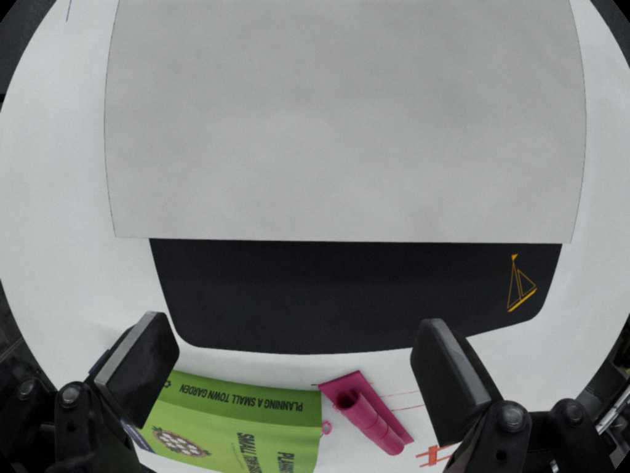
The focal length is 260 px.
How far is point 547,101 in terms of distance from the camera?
0.241 feet

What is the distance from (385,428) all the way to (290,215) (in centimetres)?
27.0

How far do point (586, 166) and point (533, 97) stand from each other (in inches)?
7.55

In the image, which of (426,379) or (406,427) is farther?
(406,427)

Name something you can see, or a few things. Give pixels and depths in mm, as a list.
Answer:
- dark pink tube (352, 400): 229 mm

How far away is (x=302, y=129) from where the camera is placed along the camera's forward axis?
8.2 cm

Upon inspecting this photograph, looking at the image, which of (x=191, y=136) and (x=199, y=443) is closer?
(x=191, y=136)

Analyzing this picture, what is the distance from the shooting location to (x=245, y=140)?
0.083 metres

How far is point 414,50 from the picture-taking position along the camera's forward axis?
72mm

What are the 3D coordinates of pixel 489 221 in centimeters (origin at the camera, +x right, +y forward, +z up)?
(7.2, 9.2, 0.6)

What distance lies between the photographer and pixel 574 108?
7.2 cm

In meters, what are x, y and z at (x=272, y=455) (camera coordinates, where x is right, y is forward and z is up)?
(-0.043, 0.197, -0.220)

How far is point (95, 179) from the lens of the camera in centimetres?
16.0

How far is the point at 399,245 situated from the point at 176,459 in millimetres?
397

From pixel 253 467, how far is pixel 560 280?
0.410 m

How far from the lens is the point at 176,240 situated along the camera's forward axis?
17.5cm

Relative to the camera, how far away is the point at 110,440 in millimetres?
34

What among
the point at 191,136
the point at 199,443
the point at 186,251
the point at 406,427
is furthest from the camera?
the point at 406,427
